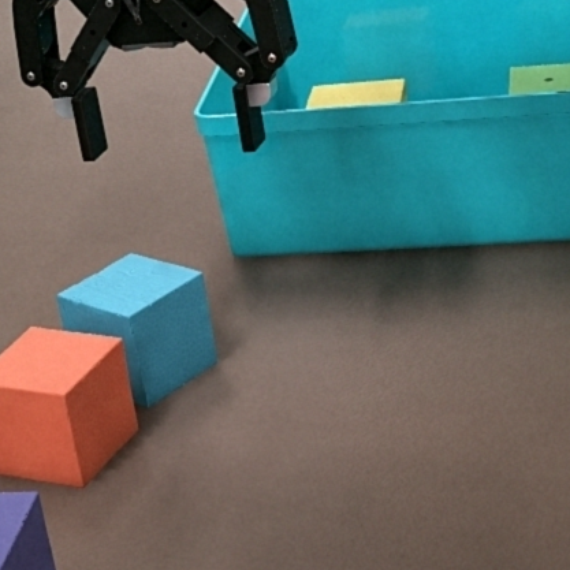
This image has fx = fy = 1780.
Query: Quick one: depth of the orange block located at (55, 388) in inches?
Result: approximately 36.1 inches
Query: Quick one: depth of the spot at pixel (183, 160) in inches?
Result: approximately 52.1 inches
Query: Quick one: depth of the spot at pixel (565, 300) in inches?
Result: approximately 41.5 inches
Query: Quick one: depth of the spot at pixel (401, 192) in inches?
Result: approximately 44.0 inches
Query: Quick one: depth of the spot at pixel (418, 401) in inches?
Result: approximately 38.3 inches
